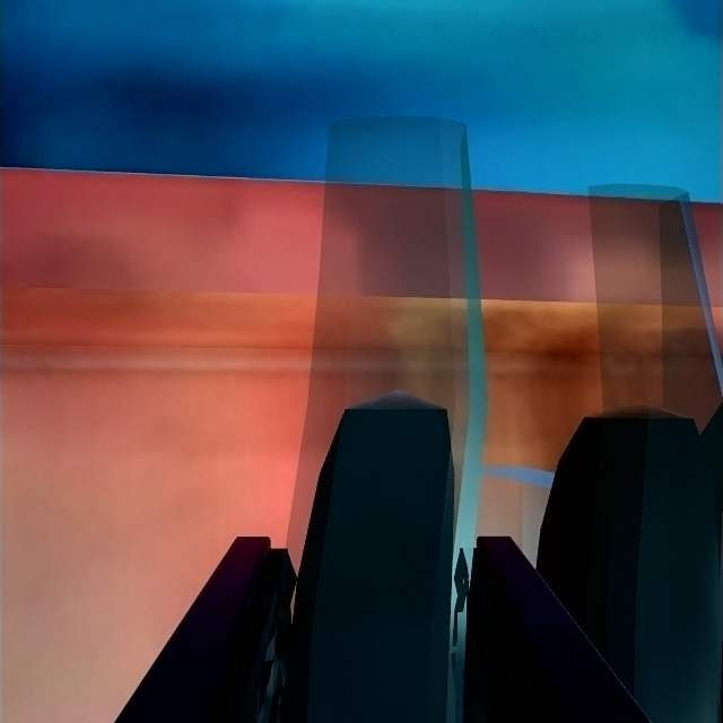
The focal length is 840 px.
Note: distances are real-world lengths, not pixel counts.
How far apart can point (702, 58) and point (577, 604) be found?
951 millimetres

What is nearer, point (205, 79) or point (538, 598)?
point (538, 598)

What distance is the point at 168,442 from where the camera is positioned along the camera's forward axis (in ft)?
0.487

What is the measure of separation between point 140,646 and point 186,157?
710 millimetres

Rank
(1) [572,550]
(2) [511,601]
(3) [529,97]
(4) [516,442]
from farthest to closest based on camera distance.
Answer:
(3) [529,97]
(4) [516,442]
(1) [572,550]
(2) [511,601]

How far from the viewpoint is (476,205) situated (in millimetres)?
137

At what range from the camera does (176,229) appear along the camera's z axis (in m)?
0.128

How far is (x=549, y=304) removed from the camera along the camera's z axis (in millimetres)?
140

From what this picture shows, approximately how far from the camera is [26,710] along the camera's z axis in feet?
0.468

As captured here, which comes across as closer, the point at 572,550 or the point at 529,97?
the point at 572,550

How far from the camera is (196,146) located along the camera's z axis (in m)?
0.804

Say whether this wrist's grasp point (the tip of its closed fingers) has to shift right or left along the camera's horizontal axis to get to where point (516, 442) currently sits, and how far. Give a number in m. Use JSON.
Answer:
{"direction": "right", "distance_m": 0.028}

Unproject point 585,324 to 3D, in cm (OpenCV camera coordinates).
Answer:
(3.9, -0.6, 14.6)

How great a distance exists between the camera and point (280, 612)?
0.251 feet

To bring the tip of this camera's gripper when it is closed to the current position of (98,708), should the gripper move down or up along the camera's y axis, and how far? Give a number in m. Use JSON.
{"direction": "down", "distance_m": 0.028}

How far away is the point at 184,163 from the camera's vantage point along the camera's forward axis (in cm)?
80.1

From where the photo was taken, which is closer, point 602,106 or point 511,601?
point 511,601

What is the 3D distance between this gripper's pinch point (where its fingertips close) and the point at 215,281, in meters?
0.063

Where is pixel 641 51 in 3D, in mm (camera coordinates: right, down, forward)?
(299, -332, 902)

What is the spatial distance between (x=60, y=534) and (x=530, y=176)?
0.791 m

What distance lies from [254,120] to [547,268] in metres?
0.724

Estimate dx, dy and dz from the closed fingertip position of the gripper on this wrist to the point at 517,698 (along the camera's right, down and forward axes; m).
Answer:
(0.009, -0.010, -0.035)

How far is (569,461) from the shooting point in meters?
0.114

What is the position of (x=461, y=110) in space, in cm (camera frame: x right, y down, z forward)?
(10.2, -25.6, 85.8)

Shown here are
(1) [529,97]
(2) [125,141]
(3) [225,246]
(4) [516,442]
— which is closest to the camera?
(3) [225,246]

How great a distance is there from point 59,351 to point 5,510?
28 mm
